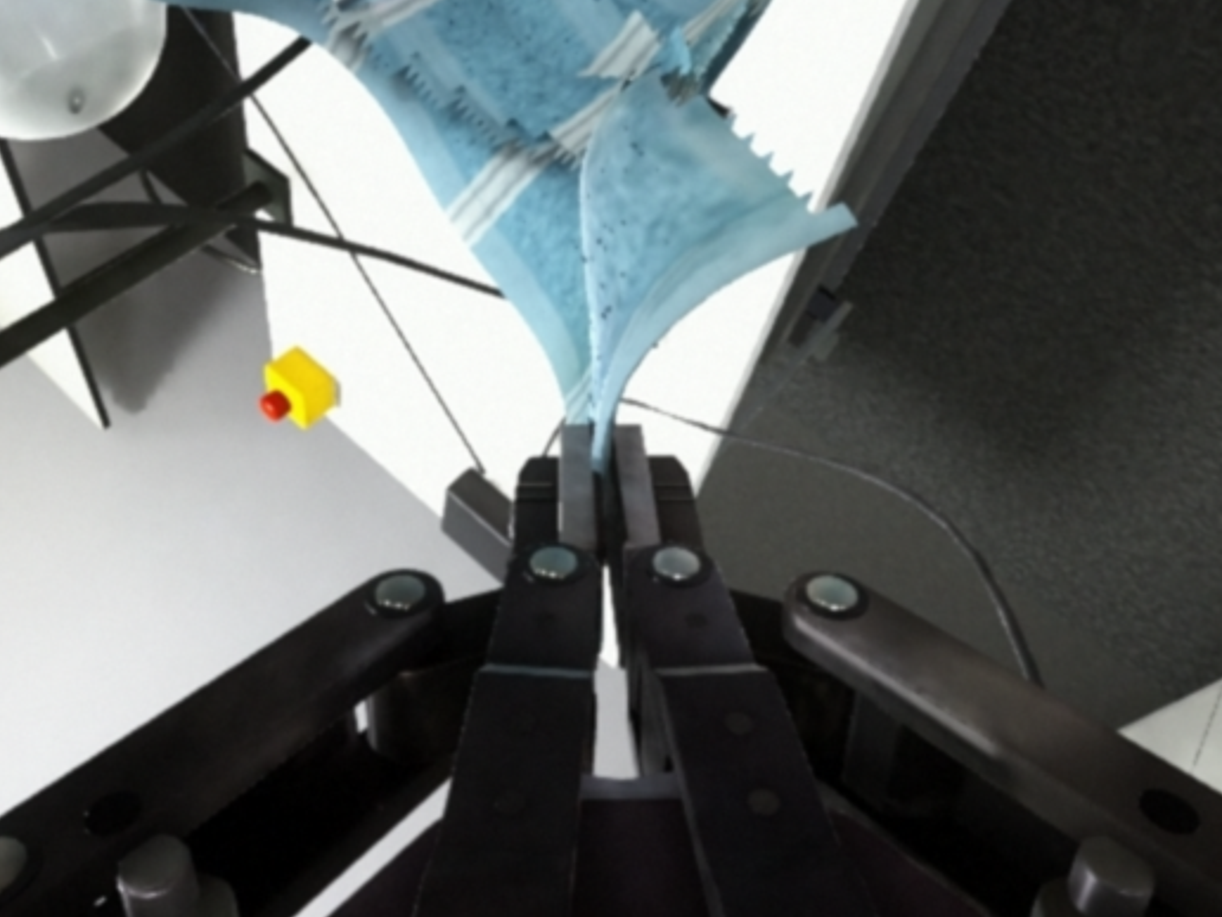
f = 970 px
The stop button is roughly 0.1 m across.
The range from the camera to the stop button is 1.3 m.
